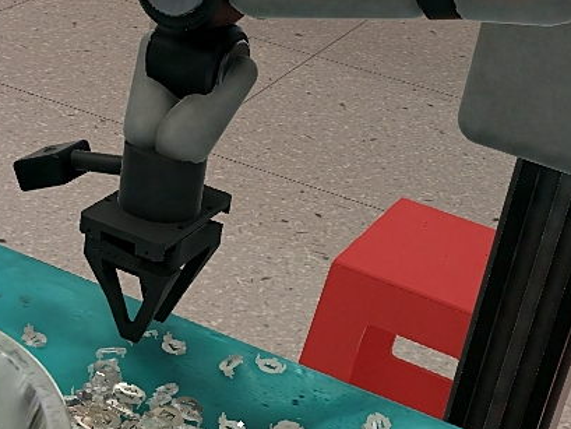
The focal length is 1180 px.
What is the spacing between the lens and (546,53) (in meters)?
0.895

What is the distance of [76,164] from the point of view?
2.680ft

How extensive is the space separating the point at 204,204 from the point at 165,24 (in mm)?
140

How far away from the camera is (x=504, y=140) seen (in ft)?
3.063

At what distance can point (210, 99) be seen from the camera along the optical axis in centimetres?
76.4

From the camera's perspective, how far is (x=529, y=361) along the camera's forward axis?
113.7 centimetres

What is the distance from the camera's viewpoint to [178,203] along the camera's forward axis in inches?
30.64

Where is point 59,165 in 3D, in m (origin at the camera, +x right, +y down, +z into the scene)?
(-0.156, -0.034, 0.808)

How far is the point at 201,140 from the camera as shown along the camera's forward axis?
765mm

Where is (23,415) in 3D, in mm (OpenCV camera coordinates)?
(-148, 113, 658)

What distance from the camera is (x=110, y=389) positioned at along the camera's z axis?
31.08 inches

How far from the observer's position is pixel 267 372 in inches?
33.25

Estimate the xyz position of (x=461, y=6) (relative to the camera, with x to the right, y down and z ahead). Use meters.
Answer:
(0.098, -0.116, 0.666)
